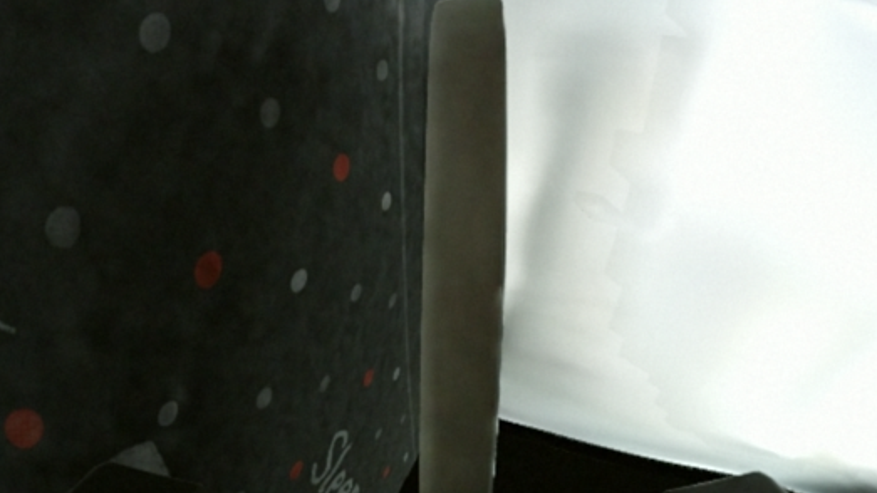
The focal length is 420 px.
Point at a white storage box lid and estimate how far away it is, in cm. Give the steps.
Position in the image: (460, 106)
Edges: (422, 280), (506, 283)
Apparent size = √((506 - 422)² + (283 - 280)²) = 84 px
Physical size ≈ 2.0 cm
Distance from the camera = focal length × physical size / apparent size = 420 × 2.0 / 84 = 10.0 cm
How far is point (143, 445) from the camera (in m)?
0.093
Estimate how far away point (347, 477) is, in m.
0.246
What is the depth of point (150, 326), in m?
0.090
